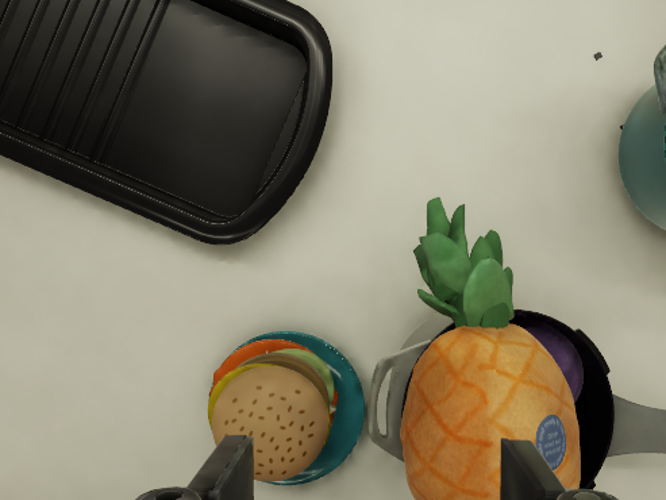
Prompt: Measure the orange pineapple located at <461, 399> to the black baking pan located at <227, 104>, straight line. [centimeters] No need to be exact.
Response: 25 centimetres

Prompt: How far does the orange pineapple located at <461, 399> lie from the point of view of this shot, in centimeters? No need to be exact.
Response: 27 centimetres

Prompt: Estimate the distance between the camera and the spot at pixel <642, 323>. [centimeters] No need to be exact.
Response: 40 centimetres

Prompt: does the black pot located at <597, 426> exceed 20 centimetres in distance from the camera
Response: Yep

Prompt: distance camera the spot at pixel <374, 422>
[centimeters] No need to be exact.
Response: 33 centimetres

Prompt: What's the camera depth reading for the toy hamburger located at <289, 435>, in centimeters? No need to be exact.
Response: 36 centimetres

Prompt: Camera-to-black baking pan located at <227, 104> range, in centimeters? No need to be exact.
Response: 42 centimetres

